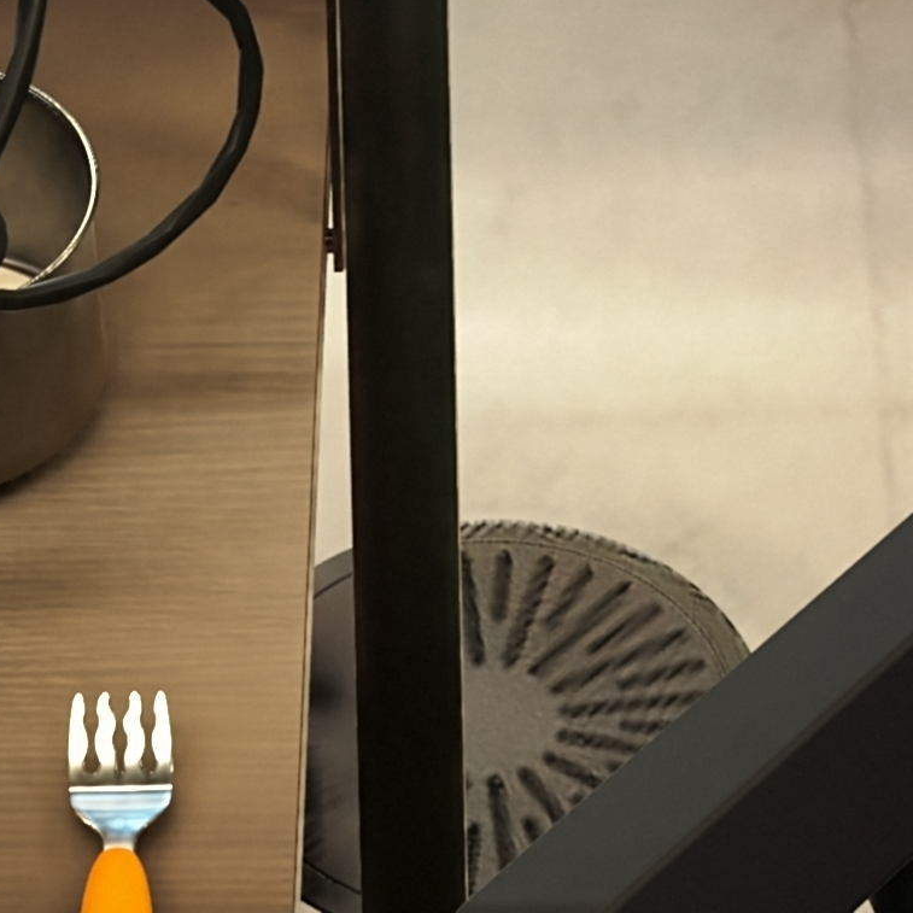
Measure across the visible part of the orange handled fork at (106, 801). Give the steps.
Physical span: about 2.4 cm
Opposite edges: (70, 801), (169, 801)
Apparent span = 169 - 70 = 99 px
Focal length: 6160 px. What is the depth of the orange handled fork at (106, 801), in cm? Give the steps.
Depth = focal length * physical span / apparent span = 6160 * 2.4 / 99 = 149.3 cm
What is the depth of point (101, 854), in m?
1.49
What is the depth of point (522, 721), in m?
2.40
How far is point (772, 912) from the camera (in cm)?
93.3
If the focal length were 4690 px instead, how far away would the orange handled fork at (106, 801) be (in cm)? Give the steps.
Depth = focal length * physical span / apparent span = 4690 * 2.4 / 99 = 113.7 cm
